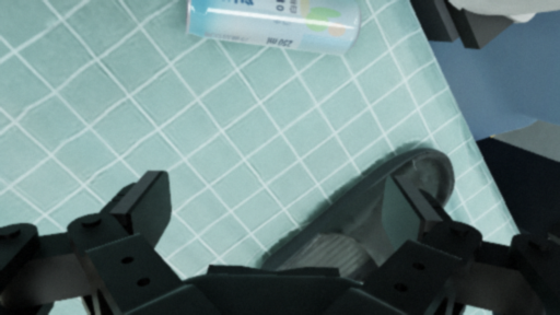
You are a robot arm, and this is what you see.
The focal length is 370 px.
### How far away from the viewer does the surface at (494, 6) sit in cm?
The estimated depth of the surface at (494, 6) from the camera is 35.3 centimetres.

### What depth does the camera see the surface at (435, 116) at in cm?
The surface at (435, 116) lies at roughly 43.1 centimetres from the camera.

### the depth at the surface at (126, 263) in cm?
The distance between the lens and the surface at (126, 263) is 8.0 centimetres.

